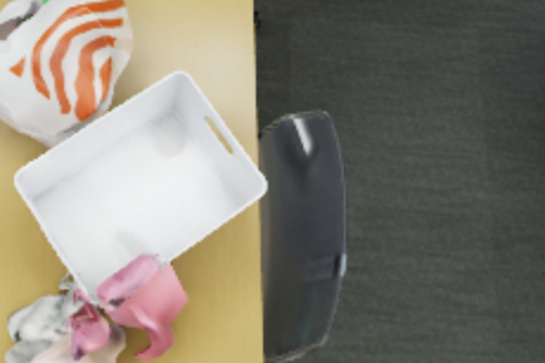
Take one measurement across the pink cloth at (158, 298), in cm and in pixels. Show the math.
Real size: about 12.2 cm
Edges: (122, 324), (179, 284)
Size in pixels = sqrt((179 - 122)^2 + (324 - 284)^2) = 70 px
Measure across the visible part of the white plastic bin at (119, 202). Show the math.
Real size: about 41.1 cm
Edges: (50, 244), (229, 128)
Size in pixels = sqrt((229 - 50)^2 + (244 - 128)^2) = 213 px
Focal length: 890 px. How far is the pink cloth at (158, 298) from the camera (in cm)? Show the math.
Depth = focal length * real size / size in pixels = 890 * 12.2 / 70 = 155.1 cm
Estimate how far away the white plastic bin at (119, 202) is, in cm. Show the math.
Depth = focal length * real size / size in pixels = 890 * 41.1 / 213 = 171.7 cm
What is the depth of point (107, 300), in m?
1.50
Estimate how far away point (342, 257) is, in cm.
158.0
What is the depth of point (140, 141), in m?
1.80
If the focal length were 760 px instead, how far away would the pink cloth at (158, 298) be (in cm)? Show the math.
Depth = focal length * real size / size in pixels = 760 * 12.2 / 70 = 132.5 cm
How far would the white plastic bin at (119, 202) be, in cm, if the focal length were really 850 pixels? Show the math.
Depth = focal length * real size / size in pixels = 850 * 41.1 / 213 = 164.0 cm
